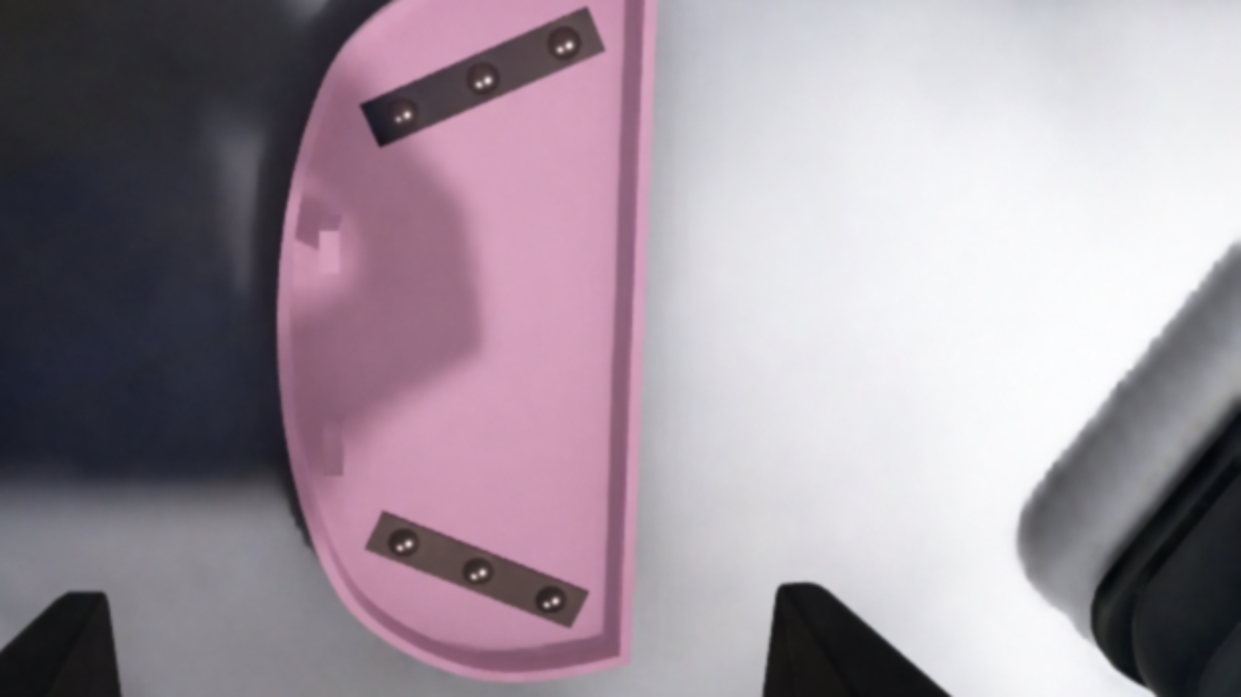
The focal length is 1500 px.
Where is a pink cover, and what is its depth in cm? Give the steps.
Position in the image: (416, 376)
Edge pixels: (277, 309), (644, 323)
Size in the image = √((644 − 277)² + (323 − 309)²) = 367 px
Physical size ≈ 3.4 cm
Depth = focal length × physical size / size in the image = 1500 × 3.4 / 367 = 13.9 cm
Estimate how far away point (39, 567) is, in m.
0.15
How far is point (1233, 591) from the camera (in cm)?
13.7
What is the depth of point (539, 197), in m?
0.14
